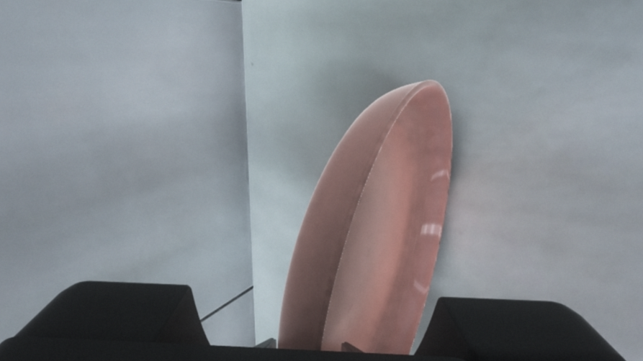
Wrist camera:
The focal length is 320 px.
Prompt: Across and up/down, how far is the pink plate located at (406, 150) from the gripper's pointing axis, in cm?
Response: 6.4cm right, then 6.4cm up

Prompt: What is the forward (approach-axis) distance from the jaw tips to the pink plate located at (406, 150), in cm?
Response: approx. 10.3cm

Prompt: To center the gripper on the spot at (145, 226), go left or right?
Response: left

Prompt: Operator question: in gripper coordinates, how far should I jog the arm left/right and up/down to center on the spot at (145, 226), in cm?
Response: 18.0cm left, then 5.1cm down

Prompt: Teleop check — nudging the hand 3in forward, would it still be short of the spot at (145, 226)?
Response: yes

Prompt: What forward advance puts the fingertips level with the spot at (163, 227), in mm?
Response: approx. 201mm

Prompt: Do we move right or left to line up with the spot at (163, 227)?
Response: left

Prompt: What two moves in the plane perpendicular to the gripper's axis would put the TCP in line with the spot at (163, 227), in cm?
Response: 16.8cm left, then 6.1cm down

